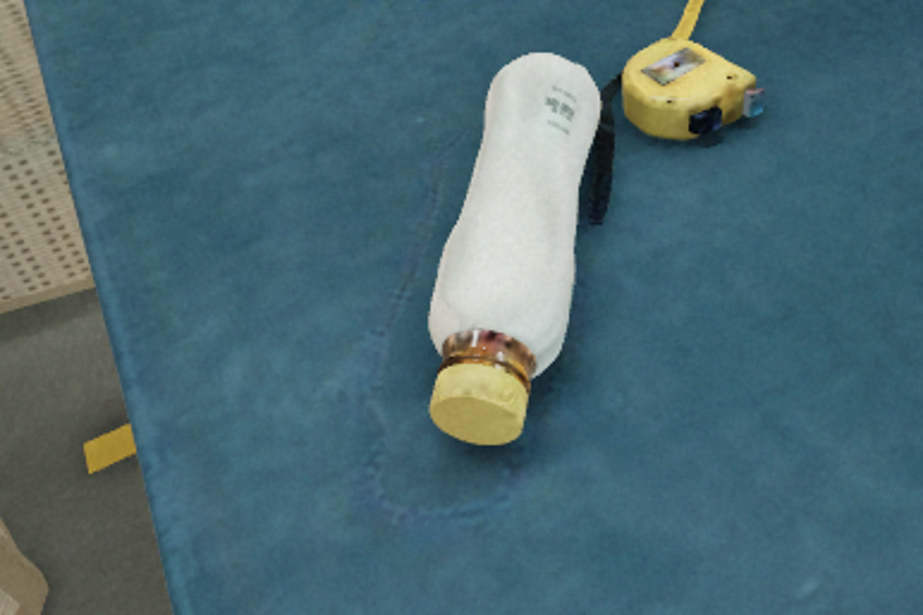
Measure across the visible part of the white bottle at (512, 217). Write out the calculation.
True size ≈ 5.5 cm
Opposite edges: (464, 207), (575, 231)
Apparent size = √((575 - 464)² + (231 - 207)²) = 114 px
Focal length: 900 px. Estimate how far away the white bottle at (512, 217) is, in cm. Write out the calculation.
Depth = focal length × true size / apparent size = 900 × 5.5 / 114 = 43.4 cm
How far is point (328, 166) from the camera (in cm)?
55.2
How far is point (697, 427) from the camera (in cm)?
39.4
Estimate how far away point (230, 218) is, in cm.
53.0
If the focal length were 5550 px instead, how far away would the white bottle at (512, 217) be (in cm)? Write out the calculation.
Depth = focal length × true size / apparent size = 5550 × 5.5 / 114 = 267.8 cm
